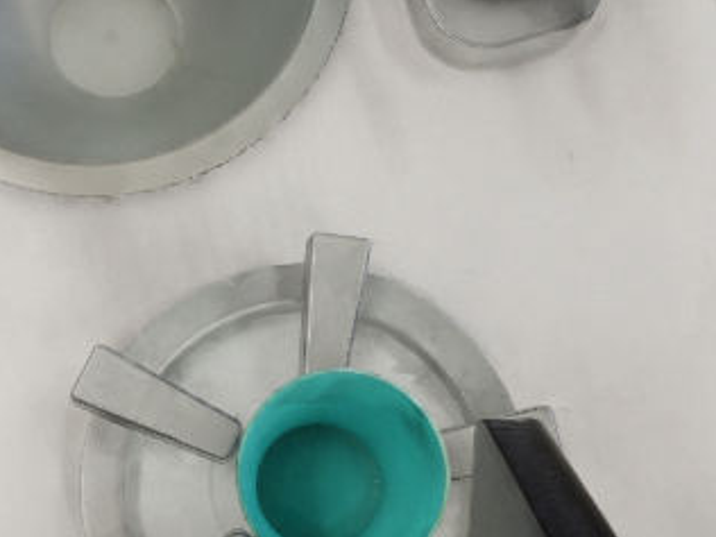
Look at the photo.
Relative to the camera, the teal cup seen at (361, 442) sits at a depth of 32.7 cm.
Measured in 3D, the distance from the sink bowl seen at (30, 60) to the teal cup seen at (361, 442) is 19.9 cm.
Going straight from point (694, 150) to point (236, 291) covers 15.5 cm.
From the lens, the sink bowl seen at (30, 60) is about 41.7 cm away.
